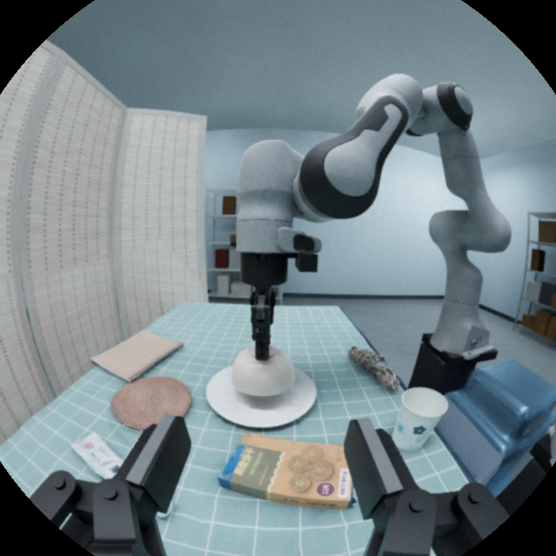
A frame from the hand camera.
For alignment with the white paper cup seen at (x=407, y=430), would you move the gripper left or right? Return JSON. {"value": "right"}
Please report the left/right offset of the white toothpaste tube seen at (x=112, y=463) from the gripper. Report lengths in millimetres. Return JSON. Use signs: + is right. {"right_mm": -203}
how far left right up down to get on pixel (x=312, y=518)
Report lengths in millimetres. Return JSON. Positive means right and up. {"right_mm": 43, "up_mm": -213}
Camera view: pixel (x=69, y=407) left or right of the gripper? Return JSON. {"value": "left"}
